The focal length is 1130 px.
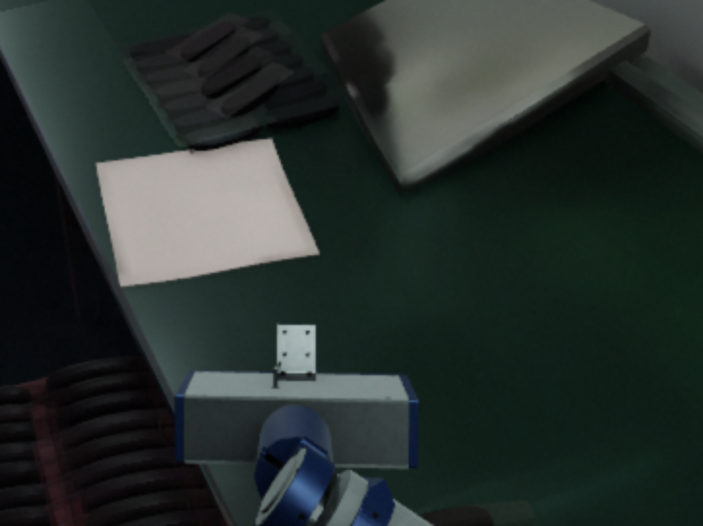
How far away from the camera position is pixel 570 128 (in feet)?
4.007

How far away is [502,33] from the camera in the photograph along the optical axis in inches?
50.61

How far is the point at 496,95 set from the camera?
3.944 feet

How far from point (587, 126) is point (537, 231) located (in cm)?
18.6

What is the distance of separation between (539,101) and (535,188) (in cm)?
11.5

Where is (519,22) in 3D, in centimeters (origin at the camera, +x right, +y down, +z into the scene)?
(19.0, -27.4, 130.1)

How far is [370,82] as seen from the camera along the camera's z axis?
122.5 centimetres

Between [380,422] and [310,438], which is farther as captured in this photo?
[380,422]

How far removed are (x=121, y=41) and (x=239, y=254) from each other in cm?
41.1

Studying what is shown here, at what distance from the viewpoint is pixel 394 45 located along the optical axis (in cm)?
127.5

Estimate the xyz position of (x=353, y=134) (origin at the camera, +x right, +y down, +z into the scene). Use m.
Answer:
(0.002, -0.136, 1.201)

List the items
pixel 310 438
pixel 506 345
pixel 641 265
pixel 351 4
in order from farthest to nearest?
pixel 351 4, pixel 641 265, pixel 506 345, pixel 310 438

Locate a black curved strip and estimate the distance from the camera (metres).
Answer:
[103,387], 0.986 metres

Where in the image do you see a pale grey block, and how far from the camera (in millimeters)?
(428, 68), 1240 millimeters

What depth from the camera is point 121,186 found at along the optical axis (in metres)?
1.118

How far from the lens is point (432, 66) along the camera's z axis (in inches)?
48.93

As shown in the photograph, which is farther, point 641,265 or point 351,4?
point 351,4

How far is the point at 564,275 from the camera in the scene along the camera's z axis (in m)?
1.054

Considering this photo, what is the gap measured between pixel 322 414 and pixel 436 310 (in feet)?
1.004
